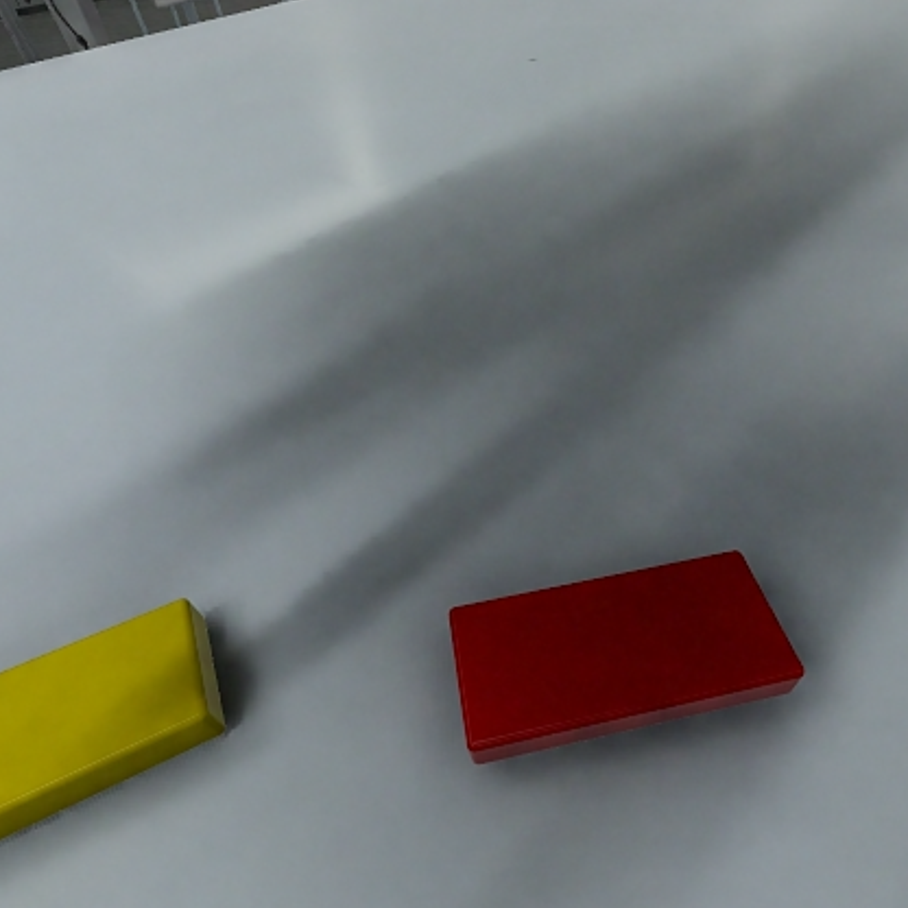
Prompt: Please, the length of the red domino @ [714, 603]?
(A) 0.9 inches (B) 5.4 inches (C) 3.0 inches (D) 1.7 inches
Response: D

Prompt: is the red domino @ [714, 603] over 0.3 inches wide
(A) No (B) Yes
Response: B

